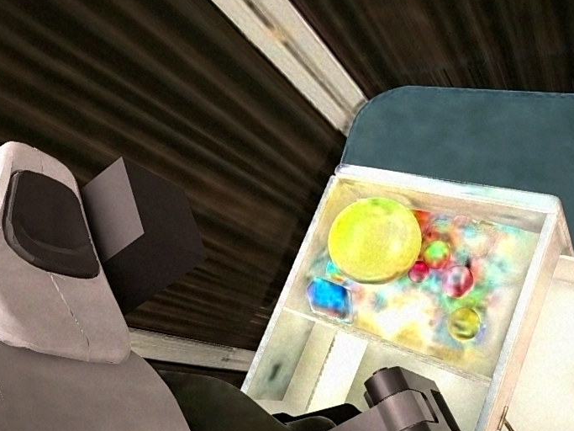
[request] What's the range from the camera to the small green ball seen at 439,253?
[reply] 29.6 centimetres
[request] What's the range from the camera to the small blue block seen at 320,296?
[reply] 31.5 centimetres
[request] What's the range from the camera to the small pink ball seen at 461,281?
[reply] 28.5 centimetres
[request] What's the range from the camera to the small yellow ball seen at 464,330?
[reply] 27.7 centimetres
